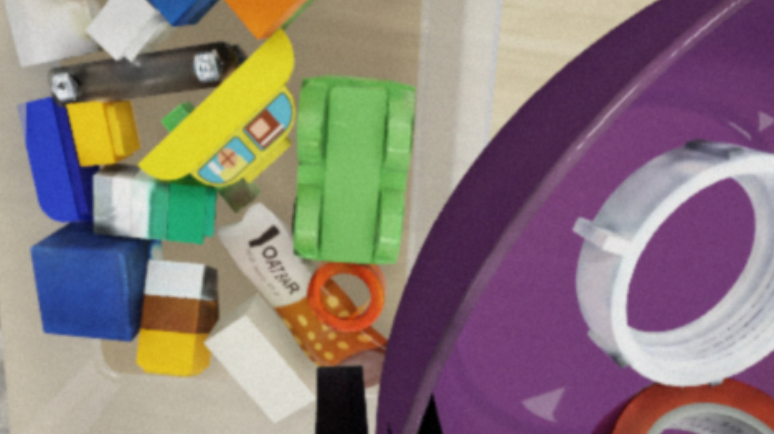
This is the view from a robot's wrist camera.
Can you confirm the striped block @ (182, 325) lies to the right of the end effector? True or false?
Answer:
False
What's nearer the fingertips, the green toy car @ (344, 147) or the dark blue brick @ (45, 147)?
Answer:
The green toy car
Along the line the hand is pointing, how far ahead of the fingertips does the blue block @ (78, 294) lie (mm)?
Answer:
Approx. 223 millimeters
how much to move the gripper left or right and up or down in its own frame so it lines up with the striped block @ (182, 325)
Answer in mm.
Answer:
Left by 88 millimeters / down by 101 millimeters
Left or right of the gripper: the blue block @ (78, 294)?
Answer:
Left
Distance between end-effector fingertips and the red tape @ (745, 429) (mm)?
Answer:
Approx. 101 millimeters
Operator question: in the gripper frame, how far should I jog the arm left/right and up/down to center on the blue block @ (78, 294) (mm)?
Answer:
Left by 140 millimeters / down by 80 millimeters
